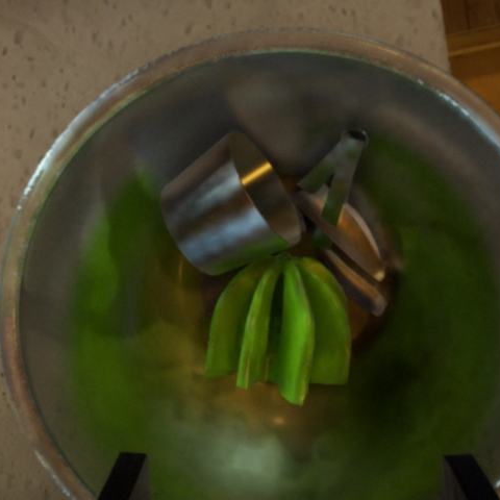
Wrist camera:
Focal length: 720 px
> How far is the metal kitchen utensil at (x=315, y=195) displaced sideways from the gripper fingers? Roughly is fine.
0.01 m to the right, approximately.
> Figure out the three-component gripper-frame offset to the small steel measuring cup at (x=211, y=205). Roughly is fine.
Travel 0.03 m to the left, 0.06 m up and 0.08 m forward.
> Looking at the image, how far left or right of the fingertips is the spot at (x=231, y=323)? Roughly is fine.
Should be 0.02 m to the left.
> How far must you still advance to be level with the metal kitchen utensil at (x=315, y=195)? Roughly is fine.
Something like 0.13 m.
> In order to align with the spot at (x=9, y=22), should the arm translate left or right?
Confirmed: left.
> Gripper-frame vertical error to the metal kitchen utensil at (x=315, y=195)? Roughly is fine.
About 0.06 m up.
